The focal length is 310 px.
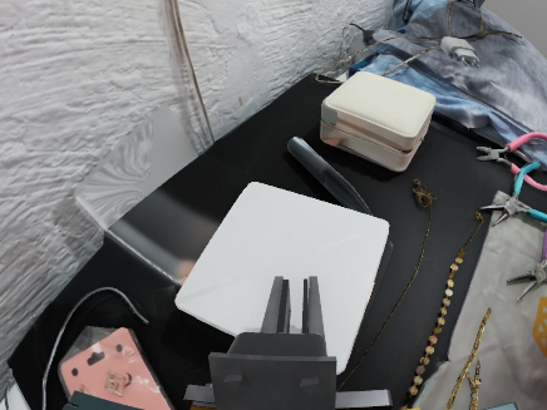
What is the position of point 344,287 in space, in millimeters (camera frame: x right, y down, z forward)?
(42, 50, 181)

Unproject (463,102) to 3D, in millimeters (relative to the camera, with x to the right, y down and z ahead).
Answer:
(228, -131, 320)

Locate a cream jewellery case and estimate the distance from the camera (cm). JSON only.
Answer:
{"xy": [394, 127], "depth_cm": 25.9}

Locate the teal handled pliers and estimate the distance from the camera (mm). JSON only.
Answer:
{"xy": [509, 205], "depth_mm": 238}

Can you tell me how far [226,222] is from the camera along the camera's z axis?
0.221m

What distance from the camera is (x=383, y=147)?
27.6cm

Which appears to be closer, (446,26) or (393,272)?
(393,272)

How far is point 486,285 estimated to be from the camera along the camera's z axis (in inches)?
7.90

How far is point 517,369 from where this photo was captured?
0.501 feet

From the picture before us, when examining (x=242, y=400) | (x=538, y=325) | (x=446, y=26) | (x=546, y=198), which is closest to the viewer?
(x=242, y=400)

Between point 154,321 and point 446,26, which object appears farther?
point 446,26

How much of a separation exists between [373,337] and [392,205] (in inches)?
4.80

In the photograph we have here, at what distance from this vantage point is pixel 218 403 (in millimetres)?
60

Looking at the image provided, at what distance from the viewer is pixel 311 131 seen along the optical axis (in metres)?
0.338

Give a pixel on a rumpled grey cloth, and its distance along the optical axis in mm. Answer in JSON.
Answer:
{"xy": [516, 65], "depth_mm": 312}

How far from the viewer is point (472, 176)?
278mm

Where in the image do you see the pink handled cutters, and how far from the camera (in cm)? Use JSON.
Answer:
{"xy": [508, 148], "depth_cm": 27.6}

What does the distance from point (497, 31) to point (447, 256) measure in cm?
41.5

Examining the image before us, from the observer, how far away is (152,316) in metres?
0.218

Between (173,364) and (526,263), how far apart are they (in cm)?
29.8

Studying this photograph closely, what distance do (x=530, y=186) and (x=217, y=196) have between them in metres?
0.329
